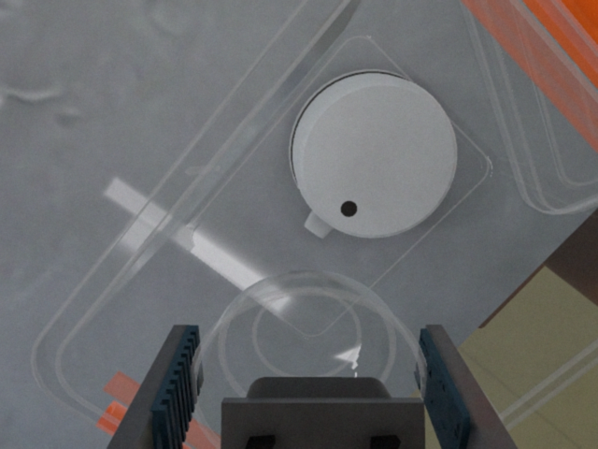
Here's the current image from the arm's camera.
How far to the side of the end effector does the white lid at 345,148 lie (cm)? Roughly 2 cm right.
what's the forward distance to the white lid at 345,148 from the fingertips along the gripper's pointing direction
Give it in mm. 87 mm in the pointing direction.
